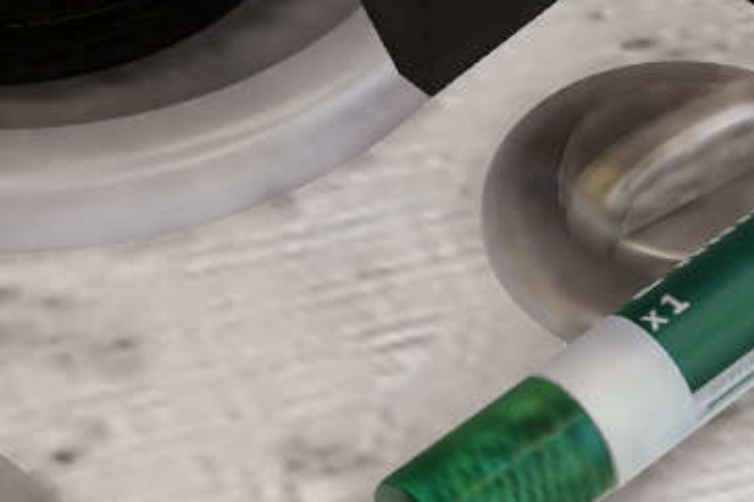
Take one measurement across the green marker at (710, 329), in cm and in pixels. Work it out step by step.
Real size ~ 1.7 cm
Edge pixels: (668, 272), (753, 387)
Size in the image = sqrt((753 - 668)**2 + (387 - 272)**2) = 143 px
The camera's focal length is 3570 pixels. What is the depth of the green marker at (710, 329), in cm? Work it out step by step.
Distance = focal length * real size / size in the image = 3570 * 1.7 / 143 = 42.4 cm
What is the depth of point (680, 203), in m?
0.455
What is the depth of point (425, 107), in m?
0.481
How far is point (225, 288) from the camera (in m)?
0.456
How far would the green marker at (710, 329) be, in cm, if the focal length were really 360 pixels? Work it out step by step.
Distance = focal length * real size / size in the image = 360 * 1.7 / 143 = 4.3 cm
